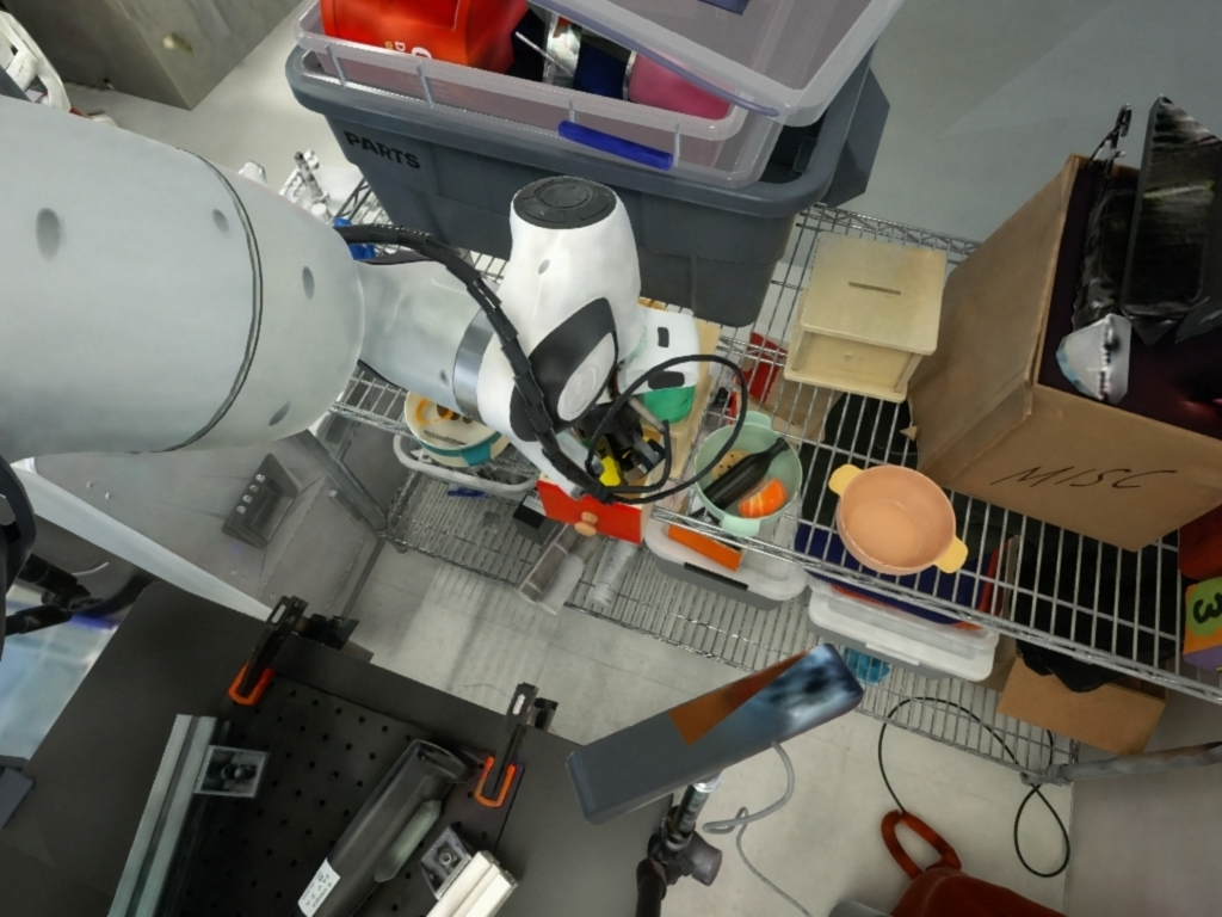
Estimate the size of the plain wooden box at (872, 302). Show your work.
Actual size ≈ 18.3 cm
Endpoints: (853, 392), (885, 241)
Apparent size = √((885 − 853)² + (392 − 241)²) = 154 px
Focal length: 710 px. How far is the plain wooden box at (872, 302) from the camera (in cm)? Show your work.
Depth = focal length × actual size / apparent size = 710 × 18.3 / 154 = 84.4 cm
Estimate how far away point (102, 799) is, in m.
0.675
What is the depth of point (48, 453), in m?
0.222
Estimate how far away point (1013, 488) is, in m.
0.771
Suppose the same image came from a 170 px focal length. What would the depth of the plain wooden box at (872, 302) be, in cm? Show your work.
Depth = focal length × actual size / apparent size = 170 × 18.3 / 154 = 20.2 cm
